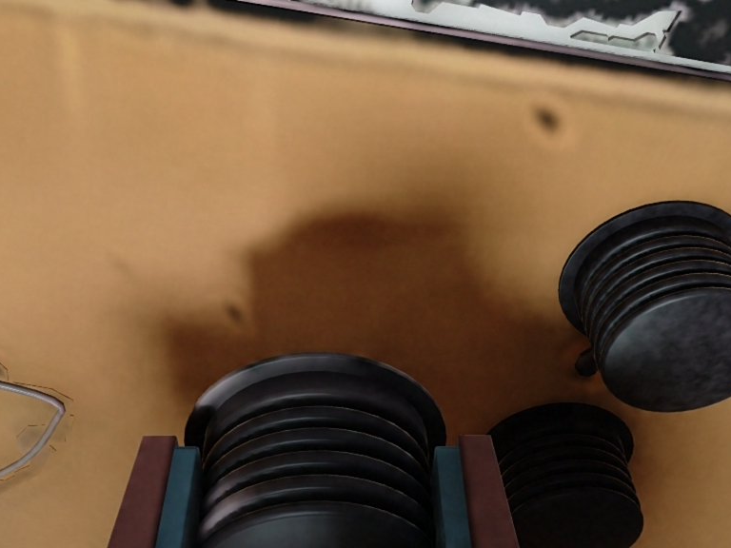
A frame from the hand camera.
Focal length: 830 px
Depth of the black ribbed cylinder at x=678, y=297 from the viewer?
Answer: 143 mm
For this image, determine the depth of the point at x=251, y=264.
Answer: 164 mm
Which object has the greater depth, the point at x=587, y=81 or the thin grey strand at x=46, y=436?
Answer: the thin grey strand at x=46, y=436
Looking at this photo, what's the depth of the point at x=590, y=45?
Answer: 141 mm
